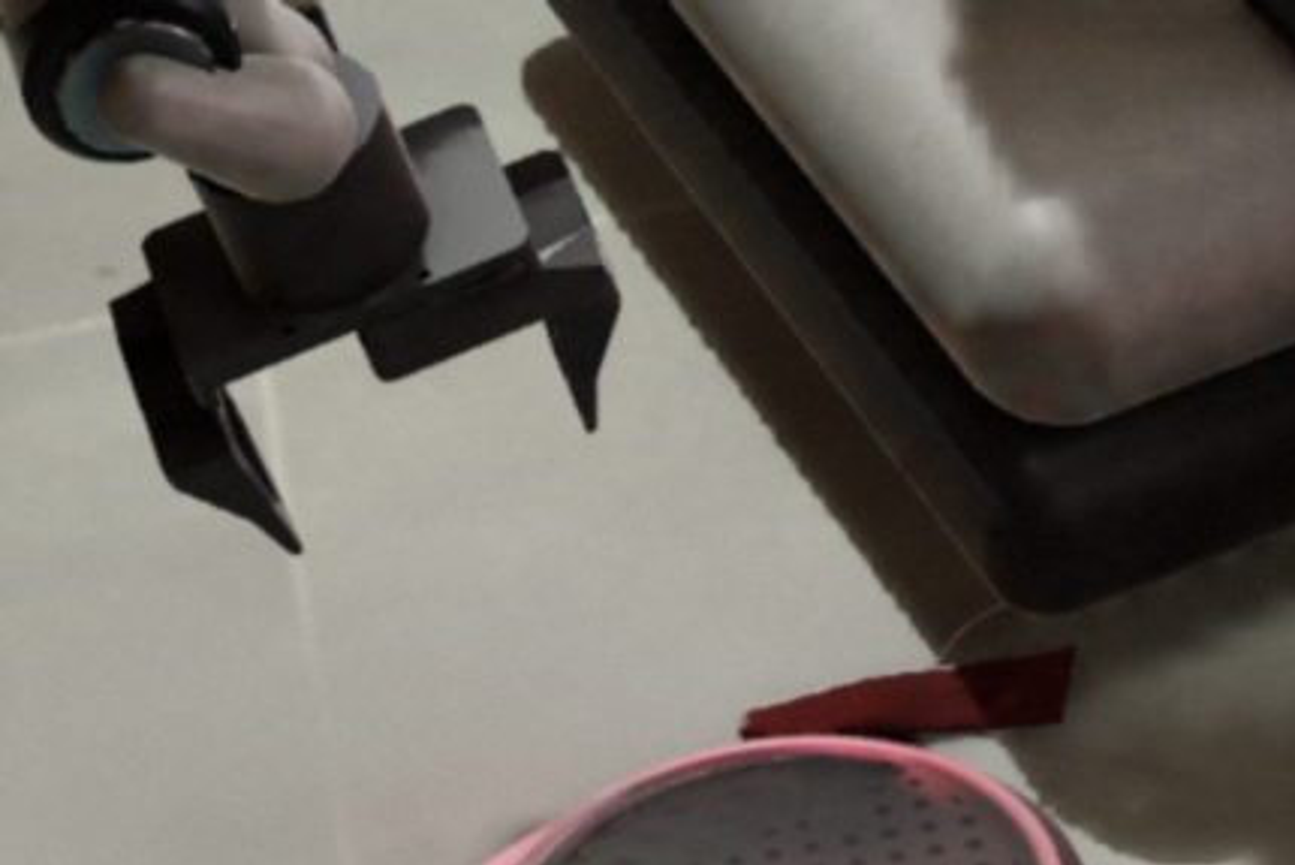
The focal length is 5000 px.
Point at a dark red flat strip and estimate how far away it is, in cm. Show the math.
Pixel: (883, 709)
Edges: (738, 732), (1068, 683)
Apparent size = sqrt((1068 - 738)**2 + (732 - 683)**2) = 334 px
True size ~ 11.5 cm
Distance from the camera = focal length * true size / apparent size = 5000 * 11.5 / 334 = 172.2 cm
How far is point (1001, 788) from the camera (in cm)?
165.5
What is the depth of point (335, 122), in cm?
132.8
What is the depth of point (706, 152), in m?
1.804
